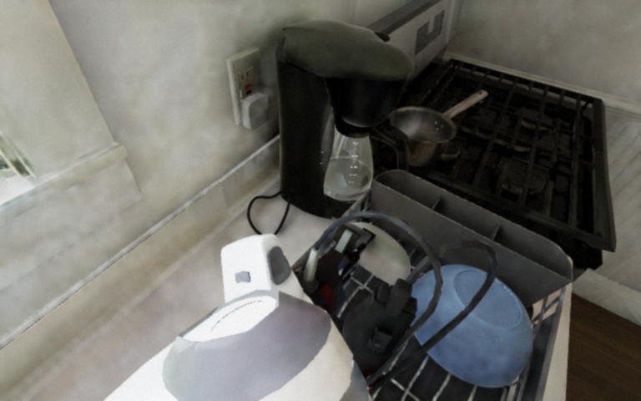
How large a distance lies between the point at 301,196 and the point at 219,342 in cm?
50.0

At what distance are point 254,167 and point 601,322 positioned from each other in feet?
6.06

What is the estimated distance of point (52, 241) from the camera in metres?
0.36

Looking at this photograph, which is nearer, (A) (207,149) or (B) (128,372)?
(B) (128,372)

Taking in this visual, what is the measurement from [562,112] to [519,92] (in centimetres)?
15.7

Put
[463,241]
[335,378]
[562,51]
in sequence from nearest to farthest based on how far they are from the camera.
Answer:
[335,378], [463,241], [562,51]

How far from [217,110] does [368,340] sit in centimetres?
42.1

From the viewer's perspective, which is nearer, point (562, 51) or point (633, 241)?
point (562, 51)

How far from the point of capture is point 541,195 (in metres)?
0.80

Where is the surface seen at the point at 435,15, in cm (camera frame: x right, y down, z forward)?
(32.5, -52.4, 89.6)

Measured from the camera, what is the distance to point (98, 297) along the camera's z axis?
461mm

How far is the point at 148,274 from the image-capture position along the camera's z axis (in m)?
0.53

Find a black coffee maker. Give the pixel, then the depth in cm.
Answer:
[327, 69], 44.6 cm

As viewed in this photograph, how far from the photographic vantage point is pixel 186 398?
0.489 ft

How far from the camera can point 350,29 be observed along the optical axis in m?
0.53

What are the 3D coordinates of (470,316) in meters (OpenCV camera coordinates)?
(0.182, 0.141, 0.385)

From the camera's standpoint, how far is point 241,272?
28.0 centimetres

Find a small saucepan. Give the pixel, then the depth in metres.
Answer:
[412,119], 0.801 metres

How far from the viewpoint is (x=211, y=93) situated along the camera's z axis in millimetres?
492
